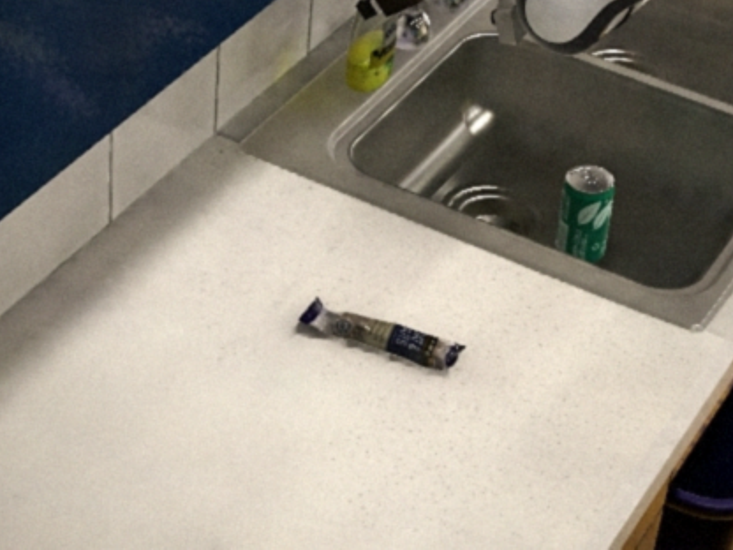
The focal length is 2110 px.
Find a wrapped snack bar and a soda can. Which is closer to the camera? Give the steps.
Wrapped snack bar: at (441, 351), depth: about 204.4 cm
Soda can: at (587, 240), depth: about 239.3 cm
Depths: 204.4 < 239.3
Closer to the camera: wrapped snack bar
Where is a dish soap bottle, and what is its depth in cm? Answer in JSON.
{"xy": [370, 71], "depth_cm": 236.4}
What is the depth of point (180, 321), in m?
2.074
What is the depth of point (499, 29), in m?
2.221
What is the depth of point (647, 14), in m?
2.881
